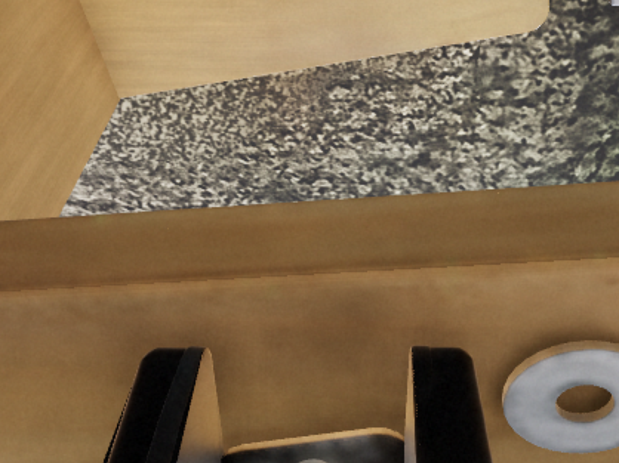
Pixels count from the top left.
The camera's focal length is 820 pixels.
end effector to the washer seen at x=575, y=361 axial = 0.8 centimeters.
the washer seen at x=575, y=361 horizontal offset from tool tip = Right 3.0 centimeters.
